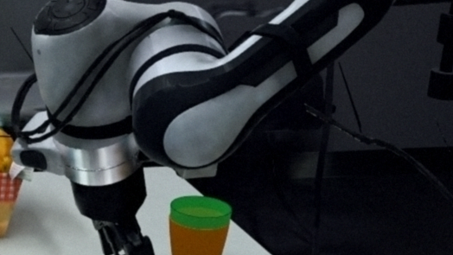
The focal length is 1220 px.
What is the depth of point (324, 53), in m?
1.051
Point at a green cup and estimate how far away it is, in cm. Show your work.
Pixel: (201, 219)
Endpoints: (170, 212), (231, 212)
Span in the image = 231 - 170 = 61 px
Actual span: about 7.9 cm
Distance = focal length * actual span / span in the image = 1220 * 7.9 / 61 = 158.0 cm
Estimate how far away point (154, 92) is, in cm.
105.1
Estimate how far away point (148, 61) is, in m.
1.087
